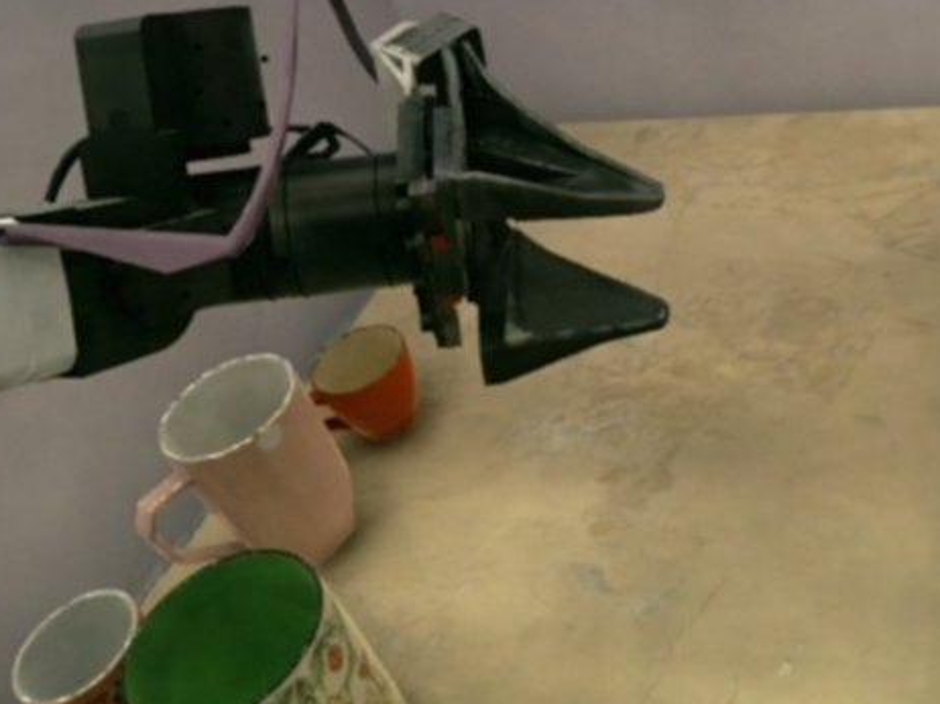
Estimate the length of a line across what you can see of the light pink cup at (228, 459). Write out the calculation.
True size ≈ 10.4 cm
Opposite edges: (166, 459), (343, 459)
Size in pixels = 343 − 166 = 177 px
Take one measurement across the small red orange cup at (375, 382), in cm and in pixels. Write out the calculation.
True size ≈ 6.8 cm
Opposite edges: (309, 382), (417, 382)
Size in pixels = 417 − 309 = 108 px
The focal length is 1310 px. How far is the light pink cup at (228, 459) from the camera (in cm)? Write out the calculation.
Depth = focal length × true size / size in pixels = 1310 × 10.4 / 177 = 77.0 cm
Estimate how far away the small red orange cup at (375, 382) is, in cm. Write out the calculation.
Depth = focal length × true size / size in pixels = 1310 × 6.8 / 108 = 82.5 cm
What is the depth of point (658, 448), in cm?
76.7
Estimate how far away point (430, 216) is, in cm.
49.8
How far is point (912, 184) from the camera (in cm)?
88.5
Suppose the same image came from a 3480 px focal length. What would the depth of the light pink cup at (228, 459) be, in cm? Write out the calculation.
Depth = focal length × true size / size in pixels = 3480 × 10.4 / 177 = 204.5 cm
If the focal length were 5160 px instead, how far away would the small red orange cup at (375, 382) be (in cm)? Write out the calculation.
Depth = focal length × true size / size in pixels = 5160 × 6.8 / 108 = 324.9 cm
